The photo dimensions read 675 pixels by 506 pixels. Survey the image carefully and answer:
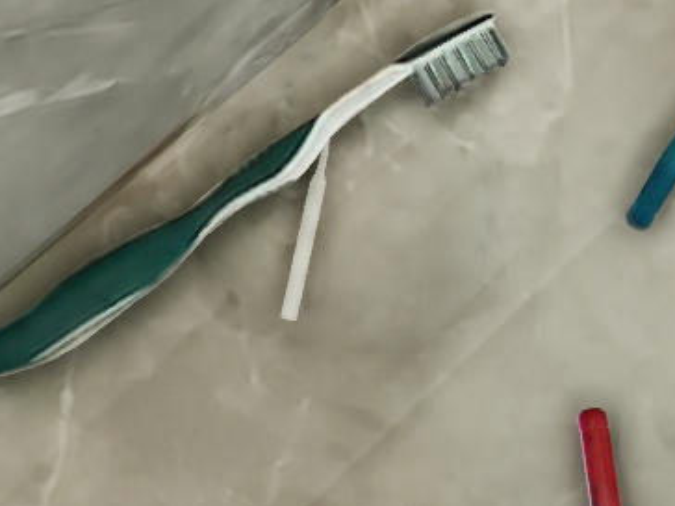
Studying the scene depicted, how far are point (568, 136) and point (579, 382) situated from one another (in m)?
0.075

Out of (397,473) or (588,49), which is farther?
(588,49)

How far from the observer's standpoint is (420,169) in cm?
36.7

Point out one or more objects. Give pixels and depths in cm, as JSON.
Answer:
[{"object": "white stick", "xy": [293, 286], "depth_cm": 35.1}]

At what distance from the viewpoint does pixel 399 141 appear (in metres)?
0.369

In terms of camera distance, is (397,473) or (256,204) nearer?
(397,473)

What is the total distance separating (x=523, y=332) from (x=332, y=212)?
0.065 meters

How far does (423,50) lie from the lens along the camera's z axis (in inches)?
14.35

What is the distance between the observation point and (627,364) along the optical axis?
1.149 ft

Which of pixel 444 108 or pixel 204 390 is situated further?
pixel 444 108

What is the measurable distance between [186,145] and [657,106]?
5.59 inches

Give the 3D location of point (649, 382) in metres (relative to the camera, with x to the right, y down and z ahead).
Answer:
(0.088, 0.037, 0.349)

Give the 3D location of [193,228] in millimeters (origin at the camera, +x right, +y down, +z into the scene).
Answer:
(-40, -7, 348)

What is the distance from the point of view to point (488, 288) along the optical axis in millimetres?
356

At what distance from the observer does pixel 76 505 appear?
0.339 m

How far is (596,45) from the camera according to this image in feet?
1.241

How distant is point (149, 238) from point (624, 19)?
160mm

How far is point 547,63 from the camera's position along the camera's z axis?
14.82 inches
